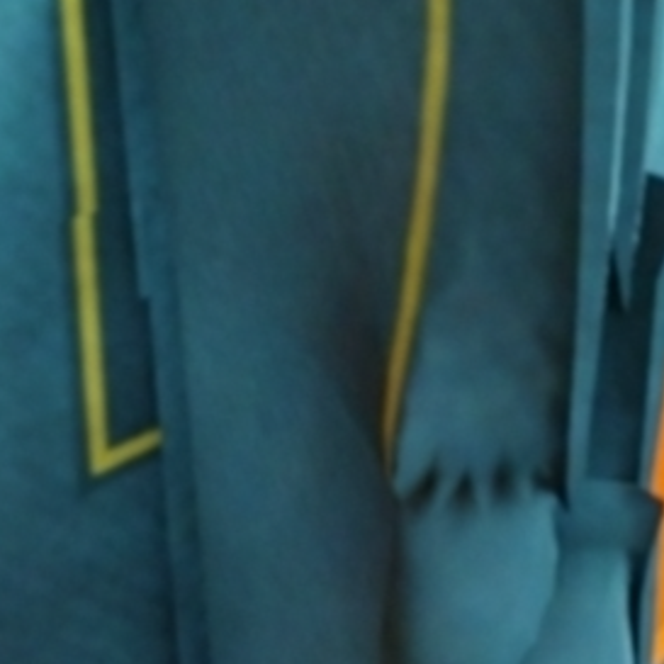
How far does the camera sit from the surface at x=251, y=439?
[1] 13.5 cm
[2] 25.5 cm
1
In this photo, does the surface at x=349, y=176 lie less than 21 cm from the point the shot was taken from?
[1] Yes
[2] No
1
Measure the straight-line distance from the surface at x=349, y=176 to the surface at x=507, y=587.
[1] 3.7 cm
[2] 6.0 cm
1
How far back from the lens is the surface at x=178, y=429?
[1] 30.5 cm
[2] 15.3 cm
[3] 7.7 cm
2
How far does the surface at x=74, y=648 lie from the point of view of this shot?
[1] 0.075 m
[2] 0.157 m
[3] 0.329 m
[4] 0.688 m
2
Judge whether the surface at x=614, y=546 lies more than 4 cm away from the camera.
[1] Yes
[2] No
1
